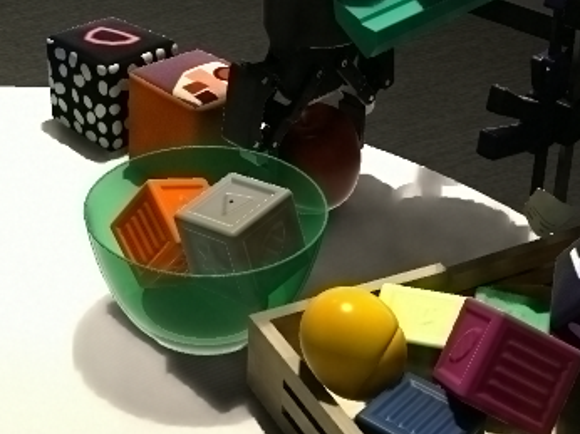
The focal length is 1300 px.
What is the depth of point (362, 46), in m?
0.79
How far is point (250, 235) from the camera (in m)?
0.76
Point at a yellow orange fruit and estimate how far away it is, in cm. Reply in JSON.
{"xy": [342, 325], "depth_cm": 69.0}
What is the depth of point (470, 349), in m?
0.68
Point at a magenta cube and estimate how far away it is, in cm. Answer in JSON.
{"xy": [488, 344], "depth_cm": 66.8}
